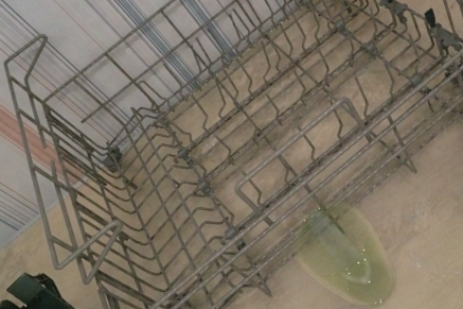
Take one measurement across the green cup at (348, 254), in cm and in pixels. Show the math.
Actual size ≈ 7.1 cm
Edges: (321, 283), (373, 230)
Size in pixels = √((373 - 321)² + (283 - 230)²) = 74 px
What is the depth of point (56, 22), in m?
0.808
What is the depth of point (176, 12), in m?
0.892
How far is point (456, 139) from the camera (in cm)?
66.0
